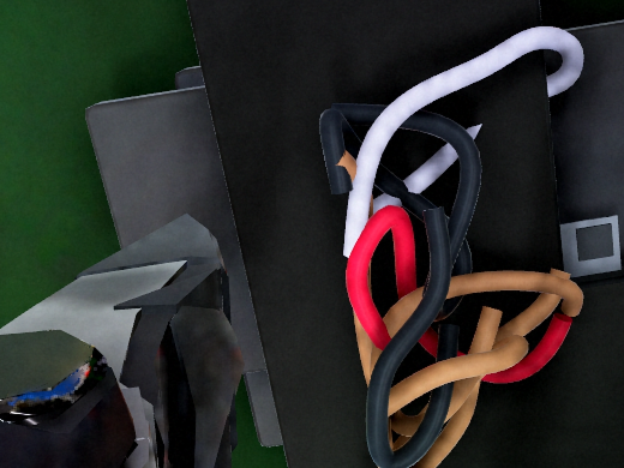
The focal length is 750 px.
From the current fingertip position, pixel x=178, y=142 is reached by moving 0.04 meters left, 0.02 meters up and 0.01 meters forward.
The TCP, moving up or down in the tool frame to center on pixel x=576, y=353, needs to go 0.01 meters down.
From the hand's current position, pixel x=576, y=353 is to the right.
